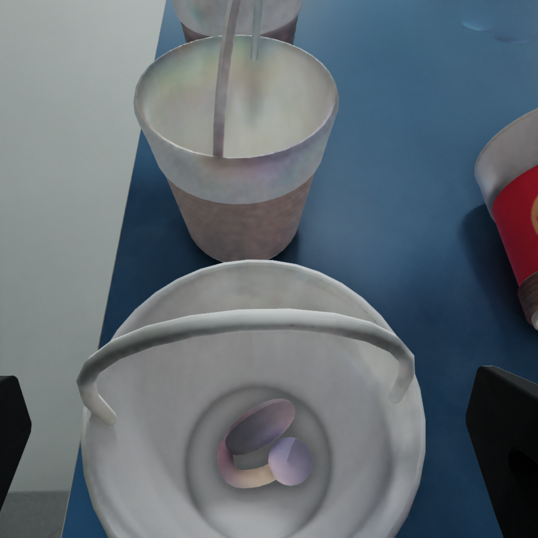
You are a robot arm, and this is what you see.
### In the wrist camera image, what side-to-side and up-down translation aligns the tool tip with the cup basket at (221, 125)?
9 millimeters left, then 43 millimeters up

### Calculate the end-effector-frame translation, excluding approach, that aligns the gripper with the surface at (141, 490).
27 millimeters left, then 34 millimeters down

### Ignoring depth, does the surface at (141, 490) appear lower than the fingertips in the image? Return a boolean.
true

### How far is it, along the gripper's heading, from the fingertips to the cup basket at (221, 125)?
69 millimeters

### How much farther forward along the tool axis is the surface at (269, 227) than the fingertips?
103 millimeters

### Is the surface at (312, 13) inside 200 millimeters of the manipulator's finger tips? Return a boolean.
false

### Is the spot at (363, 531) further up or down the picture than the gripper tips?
down

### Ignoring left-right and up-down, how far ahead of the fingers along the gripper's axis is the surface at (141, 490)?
6 millimeters

